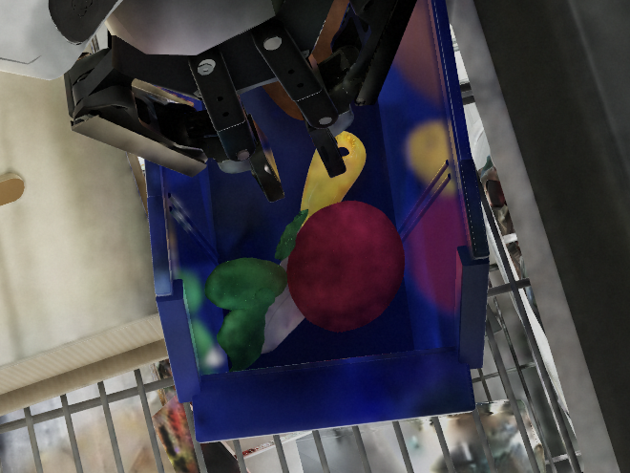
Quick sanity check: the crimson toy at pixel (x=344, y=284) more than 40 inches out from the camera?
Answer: no
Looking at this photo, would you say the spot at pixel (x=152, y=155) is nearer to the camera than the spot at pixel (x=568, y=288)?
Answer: no
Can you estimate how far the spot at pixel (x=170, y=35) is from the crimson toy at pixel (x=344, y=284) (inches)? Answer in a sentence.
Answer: The distance separating the crimson toy at pixel (x=344, y=284) and the spot at pixel (x=170, y=35) is roughly 8.4 inches.
